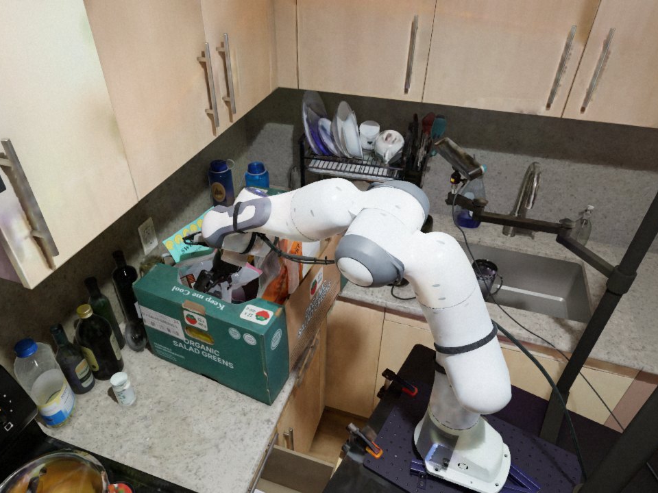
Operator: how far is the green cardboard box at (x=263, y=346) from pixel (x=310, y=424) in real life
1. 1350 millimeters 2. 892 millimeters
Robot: 2. 892 millimeters
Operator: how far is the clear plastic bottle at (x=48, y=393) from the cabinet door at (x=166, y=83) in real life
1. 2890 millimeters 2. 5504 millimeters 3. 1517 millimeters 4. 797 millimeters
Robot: 4. 797 millimeters
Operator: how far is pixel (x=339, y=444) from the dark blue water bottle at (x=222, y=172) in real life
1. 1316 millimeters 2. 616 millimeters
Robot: 1. 1316 millimeters
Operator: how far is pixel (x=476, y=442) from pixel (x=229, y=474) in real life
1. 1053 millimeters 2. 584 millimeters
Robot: 2. 584 millimeters
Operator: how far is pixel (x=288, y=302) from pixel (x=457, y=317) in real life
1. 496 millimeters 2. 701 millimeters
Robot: 1. 496 millimeters
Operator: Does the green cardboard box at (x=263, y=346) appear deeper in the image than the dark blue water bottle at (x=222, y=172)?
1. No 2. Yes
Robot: 1. No
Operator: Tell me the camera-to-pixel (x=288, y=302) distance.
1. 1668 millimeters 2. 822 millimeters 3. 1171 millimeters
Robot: 3. 1171 millimeters
